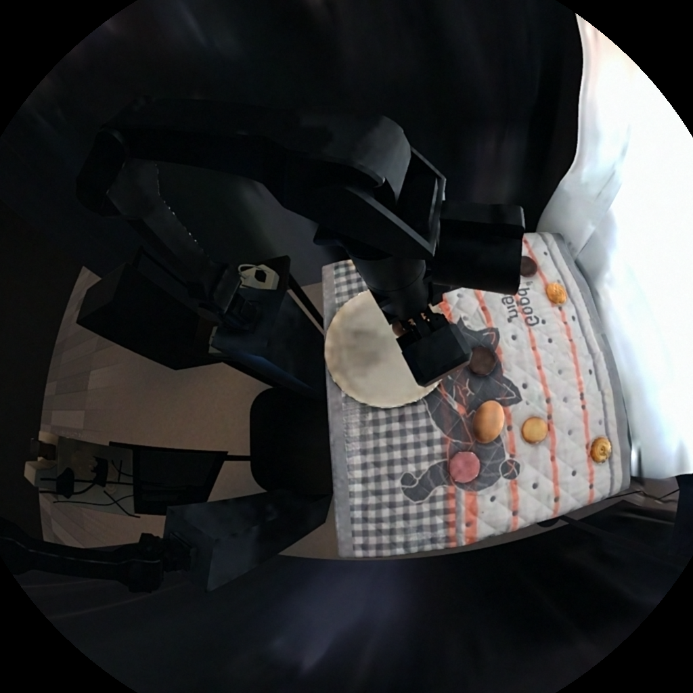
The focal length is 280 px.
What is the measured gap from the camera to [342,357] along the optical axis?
44.1 cm

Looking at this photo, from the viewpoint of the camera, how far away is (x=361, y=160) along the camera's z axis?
0.110 m

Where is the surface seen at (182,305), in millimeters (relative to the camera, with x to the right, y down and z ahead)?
(-786, -196, 1169)

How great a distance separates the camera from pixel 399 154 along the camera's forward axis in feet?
0.418

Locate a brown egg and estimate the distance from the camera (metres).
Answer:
(483, 423), 0.320 metres

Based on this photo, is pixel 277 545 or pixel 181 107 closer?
pixel 181 107

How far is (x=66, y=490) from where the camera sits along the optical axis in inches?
11.56

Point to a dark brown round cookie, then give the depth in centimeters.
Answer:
(482,367), 37.5 centimeters

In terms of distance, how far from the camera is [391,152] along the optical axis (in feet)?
0.398

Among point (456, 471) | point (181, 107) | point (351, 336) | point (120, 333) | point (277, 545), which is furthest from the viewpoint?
point (120, 333)

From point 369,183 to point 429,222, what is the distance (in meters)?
0.044

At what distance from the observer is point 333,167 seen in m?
0.113

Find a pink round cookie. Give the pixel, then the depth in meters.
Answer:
(468,463), 0.335 meters

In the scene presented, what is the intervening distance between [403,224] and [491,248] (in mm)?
61

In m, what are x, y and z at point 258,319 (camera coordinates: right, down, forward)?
(-0.171, -0.053, 0.519)

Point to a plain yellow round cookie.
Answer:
[538,428]

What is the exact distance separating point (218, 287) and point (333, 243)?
0.824ft

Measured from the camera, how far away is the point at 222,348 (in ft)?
1.710

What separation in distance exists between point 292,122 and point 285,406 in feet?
3.303

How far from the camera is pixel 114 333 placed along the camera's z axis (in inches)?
39.14

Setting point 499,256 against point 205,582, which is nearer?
point 499,256
